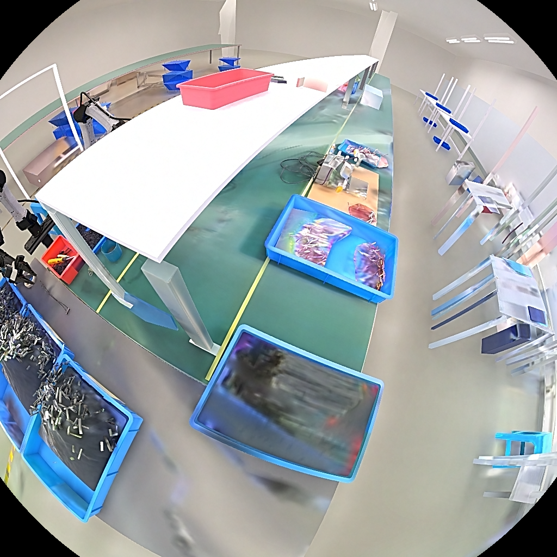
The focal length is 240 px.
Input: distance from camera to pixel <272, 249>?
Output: 0.71 m
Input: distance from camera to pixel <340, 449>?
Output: 0.45 m
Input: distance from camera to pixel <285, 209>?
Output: 0.81 m
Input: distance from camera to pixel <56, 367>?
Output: 0.42 m
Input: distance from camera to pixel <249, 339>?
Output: 0.59 m
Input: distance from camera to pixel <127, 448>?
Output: 0.42 m
